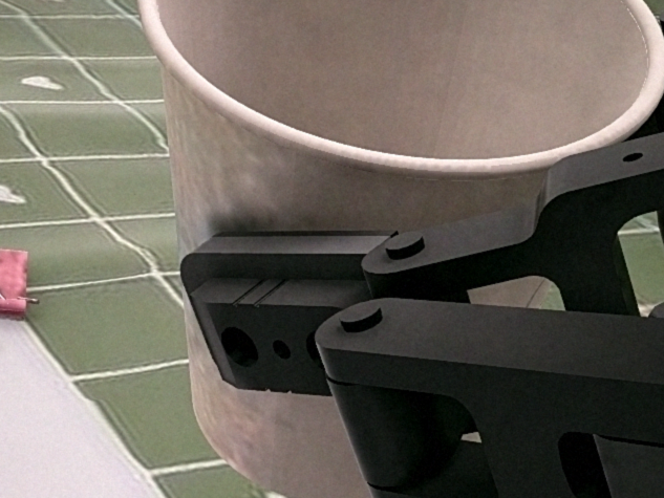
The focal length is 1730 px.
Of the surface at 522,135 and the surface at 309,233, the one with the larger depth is the surface at 522,135.
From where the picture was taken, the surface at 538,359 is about 179 mm away.
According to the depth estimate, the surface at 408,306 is 201 mm from the camera.
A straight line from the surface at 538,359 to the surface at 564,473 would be 13 mm long.
